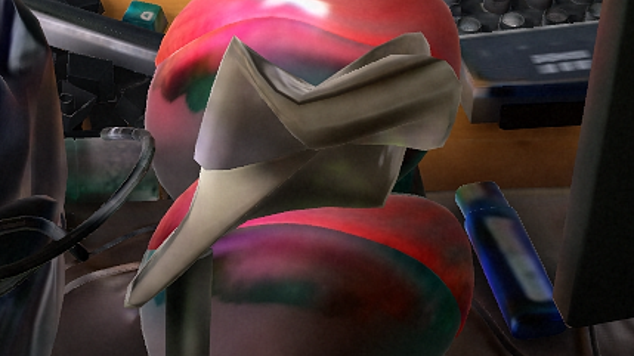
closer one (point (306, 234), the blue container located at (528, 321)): point (306, 234)
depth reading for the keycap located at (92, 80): 108.0 centimeters
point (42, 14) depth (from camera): 110.0 centimeters
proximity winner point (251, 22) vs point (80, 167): point (251, 22)
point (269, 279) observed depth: 78.9 centimeters
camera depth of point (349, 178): 71.2 centimeters
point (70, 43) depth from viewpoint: 109.6 centimeters
